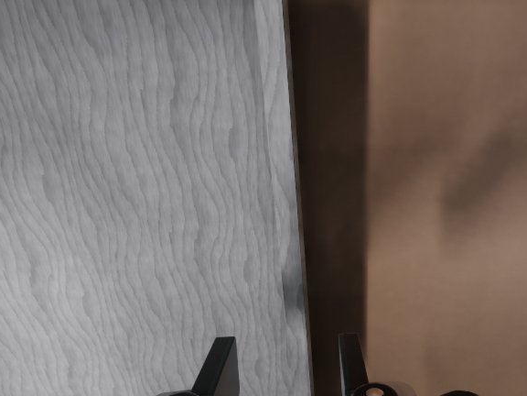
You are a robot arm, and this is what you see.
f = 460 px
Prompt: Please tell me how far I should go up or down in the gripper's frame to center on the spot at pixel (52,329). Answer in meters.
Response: In the gripper frame, the vertical correction needed to align with the spot at pixel (52,329) is 0.018 meters down.

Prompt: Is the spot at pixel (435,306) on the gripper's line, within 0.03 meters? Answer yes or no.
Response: no

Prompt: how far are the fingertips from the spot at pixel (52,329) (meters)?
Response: The distance separating the spot at pixel (52,329) from the fingertips is 0.141 meters.

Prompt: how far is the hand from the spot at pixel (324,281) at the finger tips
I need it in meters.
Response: The distance separating the spot at pixel (324,281) from the fingertips is 0.068 meters.

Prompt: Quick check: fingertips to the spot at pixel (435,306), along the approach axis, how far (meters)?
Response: To be level with the spot at pixel (435,306), the gripper must still advance 0.072 meters.

